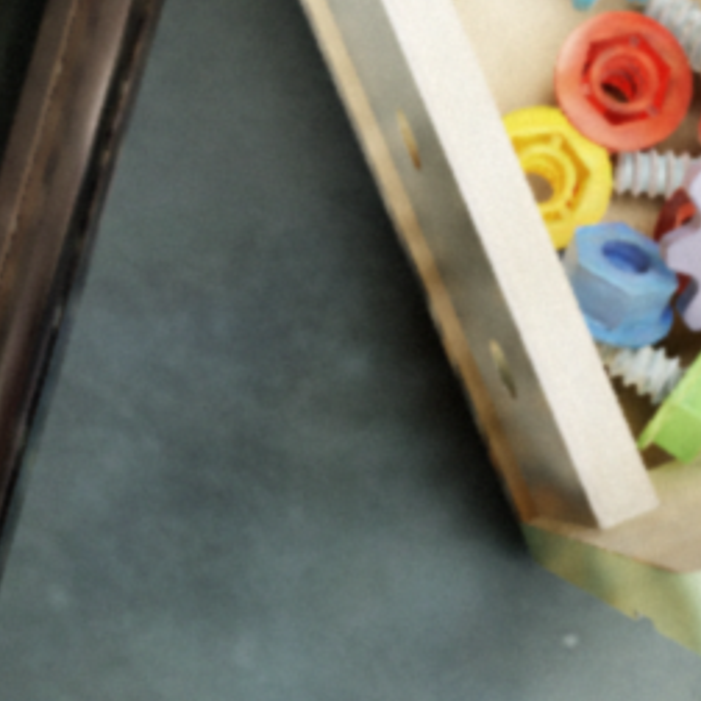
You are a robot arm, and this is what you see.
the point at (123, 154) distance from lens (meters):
0.233
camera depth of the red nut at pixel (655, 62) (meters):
0.206
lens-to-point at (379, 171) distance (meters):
0.216
